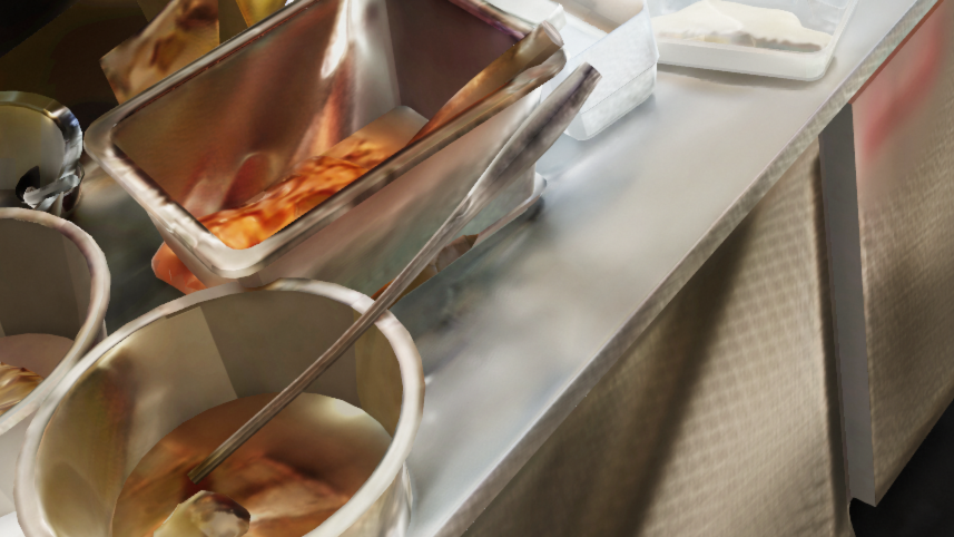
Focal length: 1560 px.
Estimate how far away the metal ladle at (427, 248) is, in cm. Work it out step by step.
Actual size ≈ 36.5 cm
Opposite edges: (232, 453), (597, 70)
Size in pixels = √((597 − 232)² + (453 − 70)²) = 529 px
Distance from the camera = focal length × actual size / size in pixels = 1560 × 36.5 / 529 = 107.6 cm
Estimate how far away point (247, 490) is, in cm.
110.9
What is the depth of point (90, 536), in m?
1.071
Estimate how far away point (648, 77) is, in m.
1.364
